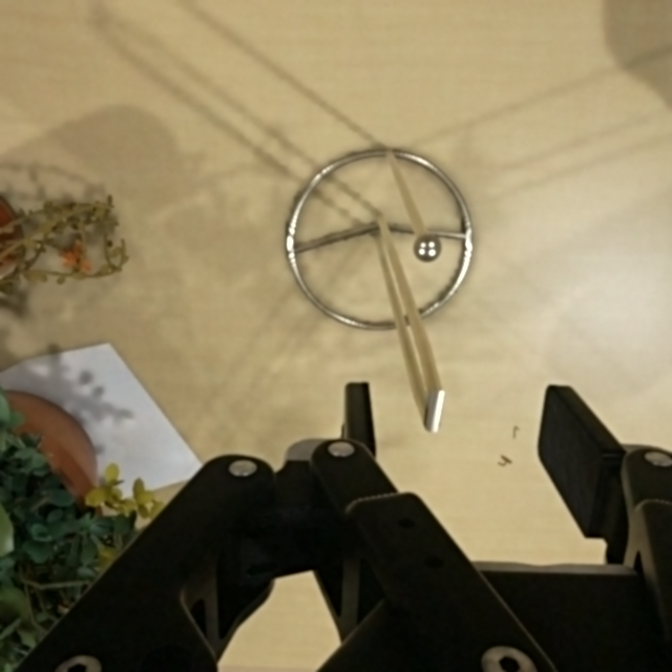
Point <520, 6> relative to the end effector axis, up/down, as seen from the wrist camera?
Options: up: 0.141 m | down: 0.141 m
up: 0.141 m
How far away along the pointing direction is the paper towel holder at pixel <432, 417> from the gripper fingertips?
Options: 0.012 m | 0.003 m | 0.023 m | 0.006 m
0.023 m
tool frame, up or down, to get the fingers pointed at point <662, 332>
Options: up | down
down
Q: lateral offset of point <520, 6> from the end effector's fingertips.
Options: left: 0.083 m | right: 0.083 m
right: 0.083 m
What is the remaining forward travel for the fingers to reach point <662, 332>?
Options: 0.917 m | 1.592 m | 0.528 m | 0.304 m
0.304 m
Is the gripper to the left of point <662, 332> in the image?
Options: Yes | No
Yes
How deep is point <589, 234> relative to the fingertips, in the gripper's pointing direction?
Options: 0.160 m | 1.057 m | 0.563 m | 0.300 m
0.300 m
